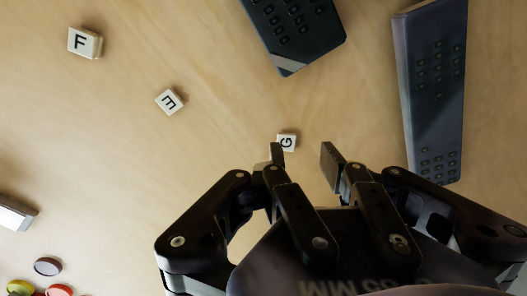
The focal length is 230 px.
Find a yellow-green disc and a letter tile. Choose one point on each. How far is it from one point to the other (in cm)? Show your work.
Yellow-green disc: at (19, 284), depth: about 29.6 cm
Letter tile: at (86, 47), depth: about 17.9 cm
Difference in the image plane: about 31.0 cm
Depth difference = 29.6 - 17.9 = 11.7 cm
Total distance = sqrt(difference in the image plane^2 + depth difference^2) = sqrt(31.0^2 + 11.7^2) = 33.1 cm
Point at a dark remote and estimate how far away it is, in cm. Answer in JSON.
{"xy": [428, 109], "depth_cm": 19.3}
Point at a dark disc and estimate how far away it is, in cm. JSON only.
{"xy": [48, 269], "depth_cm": 28.8}
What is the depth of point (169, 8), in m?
0.177
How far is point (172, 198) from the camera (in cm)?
25.4
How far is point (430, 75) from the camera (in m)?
0.180
